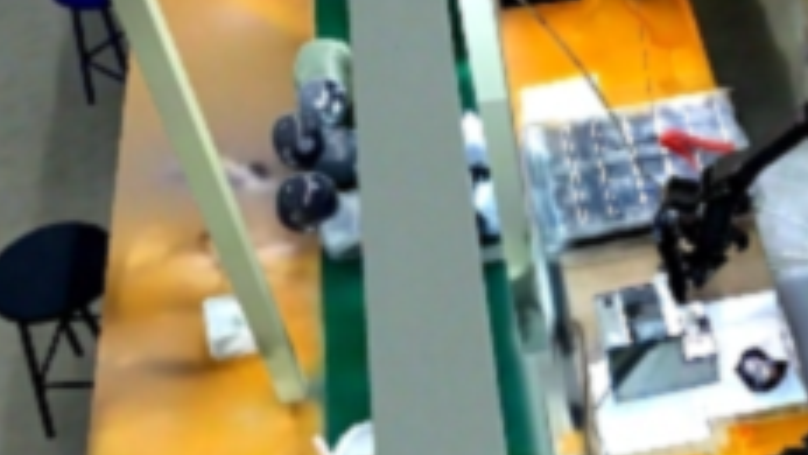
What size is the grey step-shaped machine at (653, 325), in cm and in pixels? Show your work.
Real span ≈ 18.8 cm
Edges: (645, 284), (668, 391)
Span in the image = √((668 - 645)² + (391 - 284)²) = 109 px
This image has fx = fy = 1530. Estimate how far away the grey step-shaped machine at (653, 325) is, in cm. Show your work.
Distance from the camera = focal length × real span / span in the image = 1530 × 18.8 / 109 = 263.9 cm
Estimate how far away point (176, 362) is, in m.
2.84
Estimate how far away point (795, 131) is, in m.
2.53
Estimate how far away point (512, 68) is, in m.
3.31
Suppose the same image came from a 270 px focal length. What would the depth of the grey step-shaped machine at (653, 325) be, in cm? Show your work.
Distance from the camera = focal length × real span / span in the image = 270 × 18.8 / 109 = 46.6 cm
